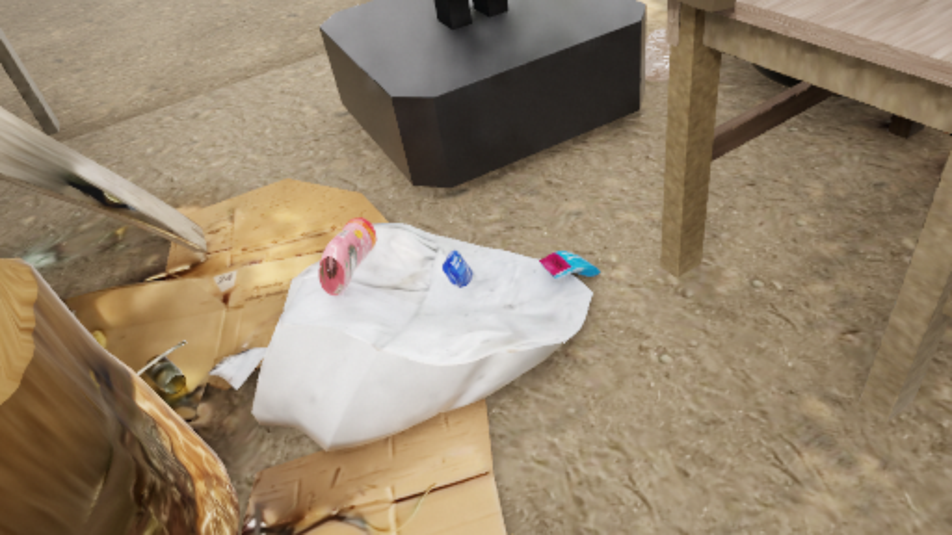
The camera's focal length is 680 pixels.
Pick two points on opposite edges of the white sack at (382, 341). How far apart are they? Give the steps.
Actual span ≈ 52.8 cm
Edge pixels: (258, 421), (517, 254)
Span in the image = √((517 - 258)² + (421 - 254)²) = 308 px
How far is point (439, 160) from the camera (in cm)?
137.6
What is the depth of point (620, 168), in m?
1.44
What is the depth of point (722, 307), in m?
1.11
